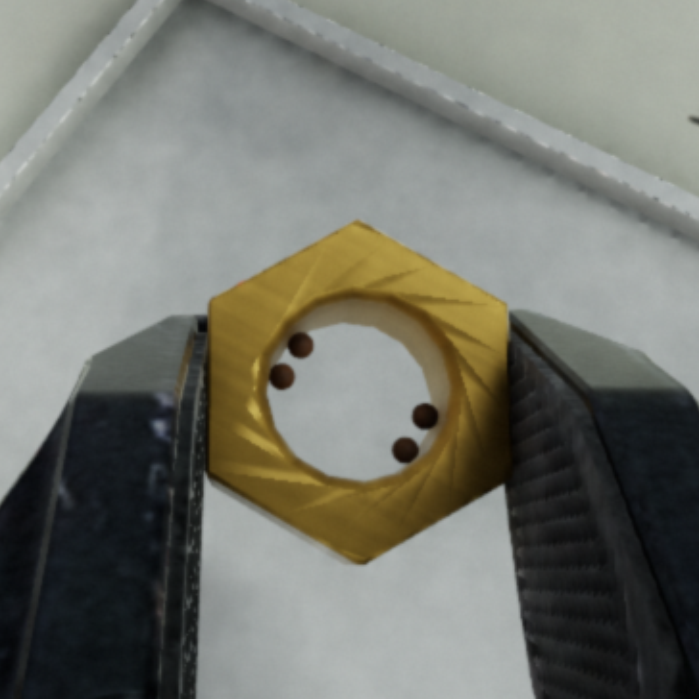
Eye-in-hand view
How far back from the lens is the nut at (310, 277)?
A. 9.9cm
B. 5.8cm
A
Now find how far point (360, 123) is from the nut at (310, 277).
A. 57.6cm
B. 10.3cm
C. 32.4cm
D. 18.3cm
B
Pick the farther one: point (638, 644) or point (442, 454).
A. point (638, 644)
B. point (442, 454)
B
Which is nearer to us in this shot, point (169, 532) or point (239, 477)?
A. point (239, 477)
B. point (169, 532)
B
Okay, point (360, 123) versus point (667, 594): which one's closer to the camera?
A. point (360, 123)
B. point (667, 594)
B
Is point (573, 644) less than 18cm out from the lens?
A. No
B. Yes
B
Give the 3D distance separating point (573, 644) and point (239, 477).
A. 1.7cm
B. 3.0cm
B
